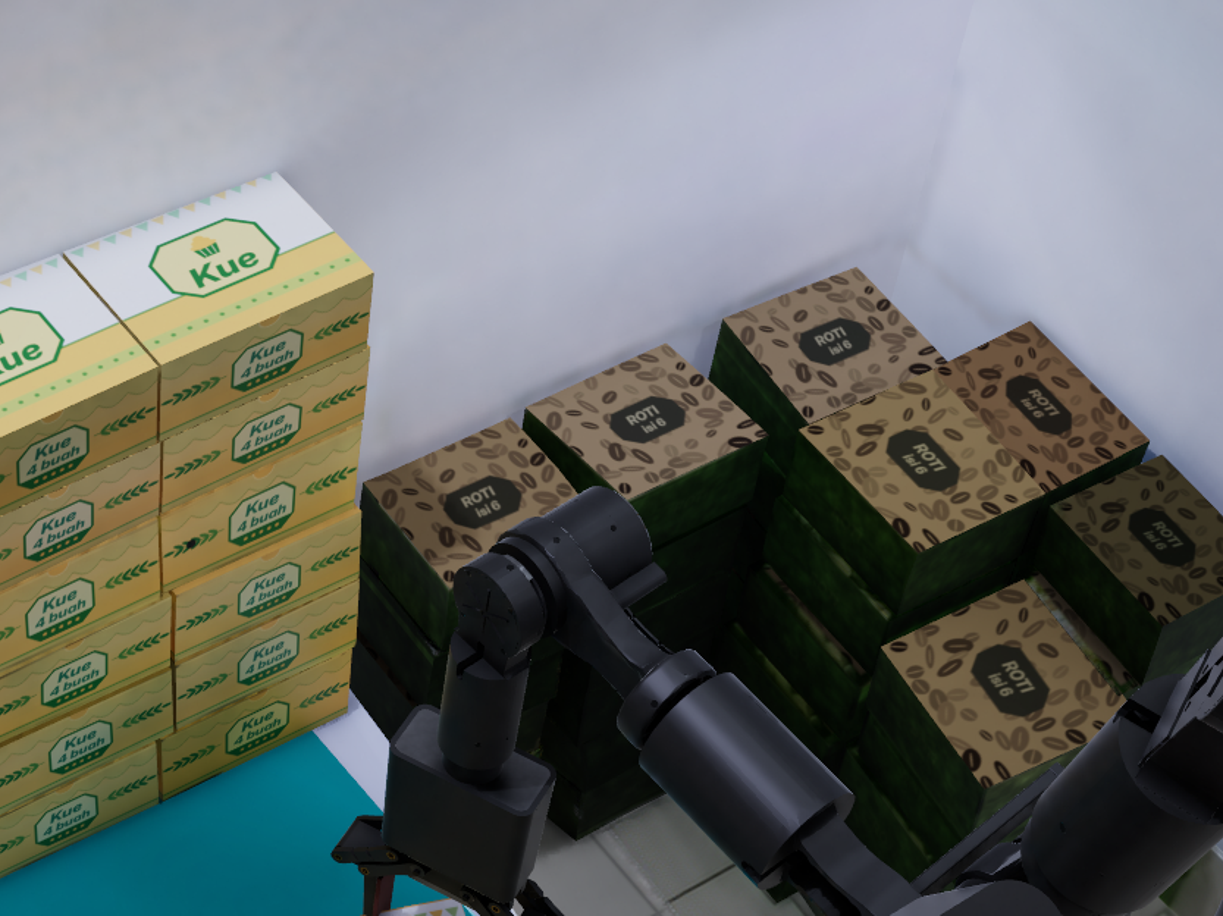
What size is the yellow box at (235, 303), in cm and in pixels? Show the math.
True size ≈ 13.1 cm
Endpoints: (190, 204), (275, 390)
Size in pixels = √((275 - 190)² + (390 - 204)²) = 205 px
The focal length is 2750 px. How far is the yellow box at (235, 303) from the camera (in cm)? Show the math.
Depth = focal length · true size / size in pixels = 2750 · 13.1 / 205 = 175.7 cm
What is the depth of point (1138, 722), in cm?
126.5
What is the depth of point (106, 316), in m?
1.656
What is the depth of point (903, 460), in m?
2.088
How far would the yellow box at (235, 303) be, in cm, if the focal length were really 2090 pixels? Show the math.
Depth = focal length · true size / size in pixels = 2090 · 13.1 / 205 = 133.6 cm
